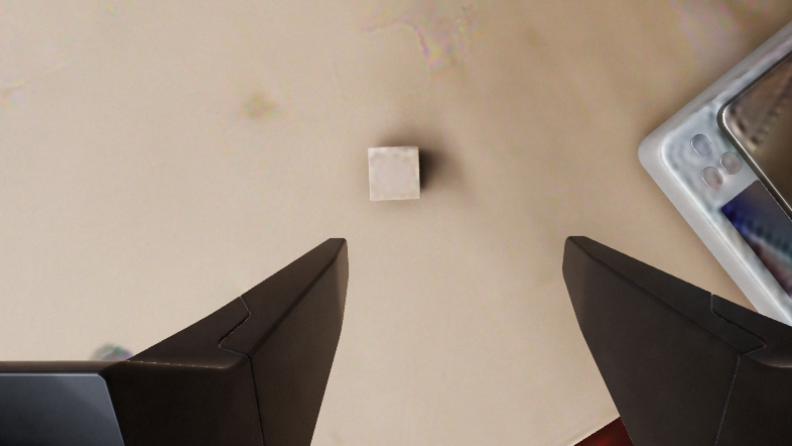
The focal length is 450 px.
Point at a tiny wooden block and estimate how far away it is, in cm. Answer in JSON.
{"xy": [394, 184], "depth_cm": 16.1}
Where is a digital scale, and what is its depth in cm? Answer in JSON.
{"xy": [763, 145], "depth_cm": 15.9}
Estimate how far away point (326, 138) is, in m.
0.181
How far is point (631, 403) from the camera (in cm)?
8.0
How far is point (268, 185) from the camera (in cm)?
18.1
